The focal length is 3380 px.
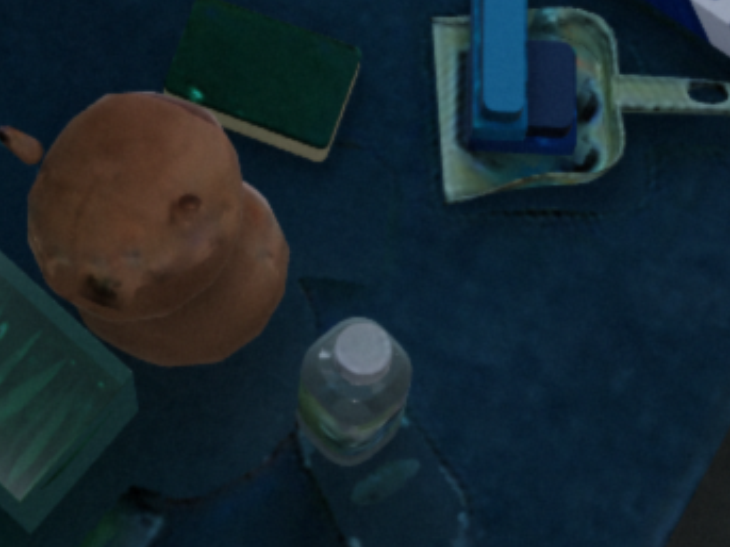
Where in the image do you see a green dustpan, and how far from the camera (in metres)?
(452, 37), 2.178 metres

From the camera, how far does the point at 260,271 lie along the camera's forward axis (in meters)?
2.022

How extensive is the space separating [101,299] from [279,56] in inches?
9.71

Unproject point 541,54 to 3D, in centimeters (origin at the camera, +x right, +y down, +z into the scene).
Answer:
(11.2, -13.9, 213.9)

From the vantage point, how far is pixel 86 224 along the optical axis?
1.955m

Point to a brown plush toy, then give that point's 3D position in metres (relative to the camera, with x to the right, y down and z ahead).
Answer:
(169, 286), at (-0.114, 0.007, 1.968)

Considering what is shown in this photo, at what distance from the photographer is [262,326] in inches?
80.55

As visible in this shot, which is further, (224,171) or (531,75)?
(531,75)

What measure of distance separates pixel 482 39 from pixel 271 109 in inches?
5.51

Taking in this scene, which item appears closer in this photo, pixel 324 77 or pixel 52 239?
pixel 52 239

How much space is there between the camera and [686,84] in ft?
7.067

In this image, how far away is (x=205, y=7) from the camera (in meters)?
2.143

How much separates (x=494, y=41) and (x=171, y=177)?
26.4 centimetres

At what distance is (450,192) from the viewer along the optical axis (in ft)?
7.014

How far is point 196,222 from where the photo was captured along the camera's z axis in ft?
6.447

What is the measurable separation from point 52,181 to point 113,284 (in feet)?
0.235

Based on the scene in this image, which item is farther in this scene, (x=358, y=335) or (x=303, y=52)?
(x=303, y=52)

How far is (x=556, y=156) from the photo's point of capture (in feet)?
7.064

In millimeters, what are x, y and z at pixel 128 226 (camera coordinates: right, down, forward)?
(-136, -27, 1953)
